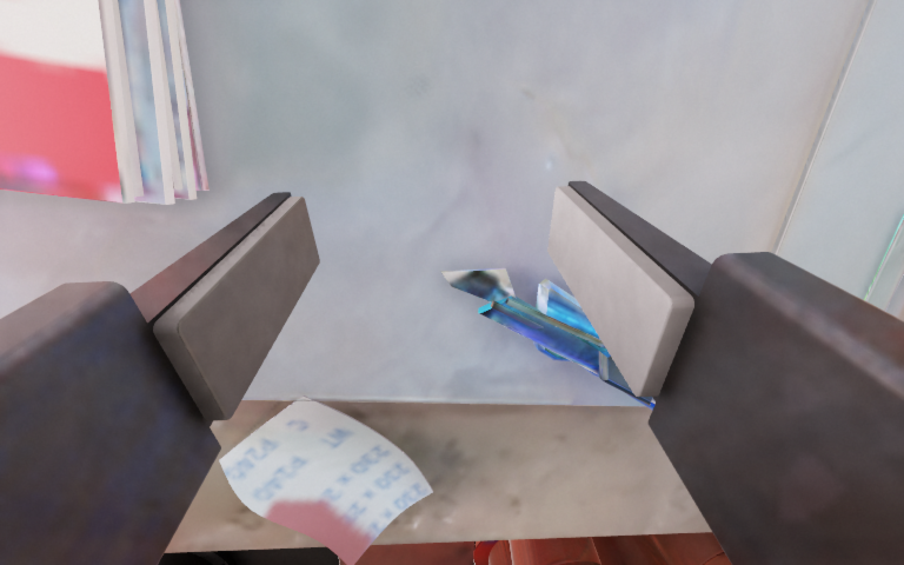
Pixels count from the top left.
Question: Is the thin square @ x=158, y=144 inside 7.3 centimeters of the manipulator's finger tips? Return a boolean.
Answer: false

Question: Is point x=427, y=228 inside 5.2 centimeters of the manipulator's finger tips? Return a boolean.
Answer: false

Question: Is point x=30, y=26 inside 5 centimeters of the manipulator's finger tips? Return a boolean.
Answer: false

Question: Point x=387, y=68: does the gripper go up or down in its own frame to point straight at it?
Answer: up

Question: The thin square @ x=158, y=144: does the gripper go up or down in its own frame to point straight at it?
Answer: up

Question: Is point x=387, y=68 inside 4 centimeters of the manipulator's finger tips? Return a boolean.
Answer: false

